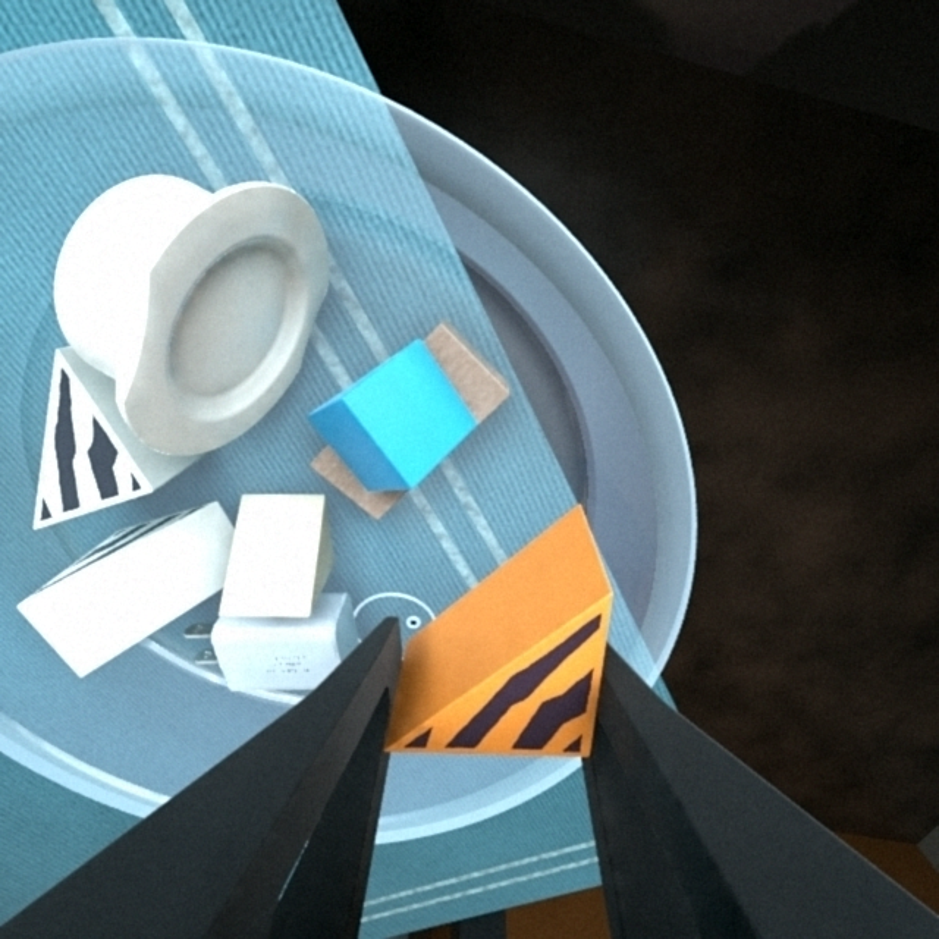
[request] Along the approach direction, how far must the gripper still advance to reach the white dish at (184, 316)? Give it in cm. Leave out the unit.
[reply] 1.4
[request] Which way should I jog the tool to line it up with the white prism at (113, 602), left or right?
[reply] left
[request] Need to align with the white dish at (184, 316): what's my horizontal and vertical correction? Give it in cm. Leave out the unit. Positive means right and down.
[reply] (-6.2, -7.1)
[request] How far is the blue block at (370, 429) from the fingertips, broken down into sideways, up-down and forward-back? Give it in cm. Leave out the unit. Use signs: + is right and down and forward.
[reply] (-2.9, -4.3, +2.4)
[request] distance gripper fingertips→the beige wedge at (269, 578)? Give it in cm. Leave out the unit.
[reply] 7.9
[request] Looking down the gripper's axis, how far ahead of the tips is the white prism at (113, 602)? Give it in cm. Leave out the unit.
[reply] 2.6
[request] if the hand moves 3 centimeters straight ahead, does it still fall short of the brown wooden block at (486, 393)
(yes/no)
[reply] yes
